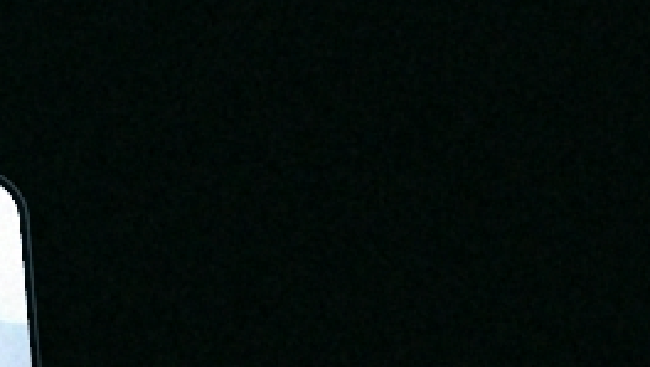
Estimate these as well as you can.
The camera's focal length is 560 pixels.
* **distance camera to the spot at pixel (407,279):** 19 cm
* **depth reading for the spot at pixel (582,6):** 20 cm
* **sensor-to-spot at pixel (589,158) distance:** 20 cm
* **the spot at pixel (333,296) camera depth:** 18 cm
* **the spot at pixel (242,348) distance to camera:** 17 cm
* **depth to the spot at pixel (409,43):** 19 cm
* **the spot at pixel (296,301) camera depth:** 18 cm
